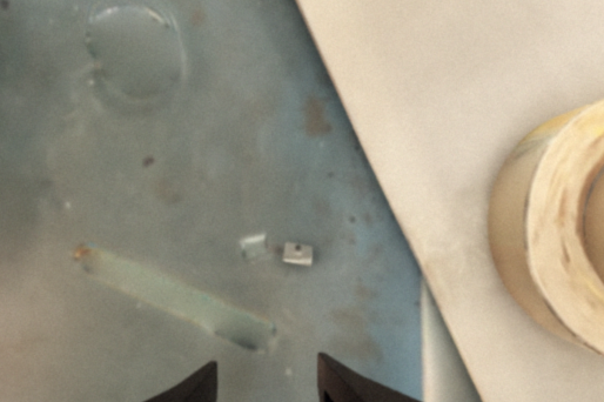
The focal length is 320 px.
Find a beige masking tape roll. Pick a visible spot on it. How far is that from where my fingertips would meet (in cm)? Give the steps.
Where the fingertips would meet: pixel (267, 371), depth ≈ 12.9 cm
Beige masking tape roll: pixel (568, 280), depth ≈ 14.8 cm
Forward = object depth - fingertip depth = 14.8 - 12.9 = 1.9 cm
Right of the fingertips ≈ 14.0 cm
Down from the fingertips ≈ -3.2 cm
Straight-line distance = sqrt(forward^2 + right^2 + down^2) = sqrt(1.9^2 + 14.0^2 + (-3.2)^2) = 14.5 cm
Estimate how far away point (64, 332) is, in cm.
19.3
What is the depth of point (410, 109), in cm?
18.0
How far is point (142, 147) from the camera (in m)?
0.199
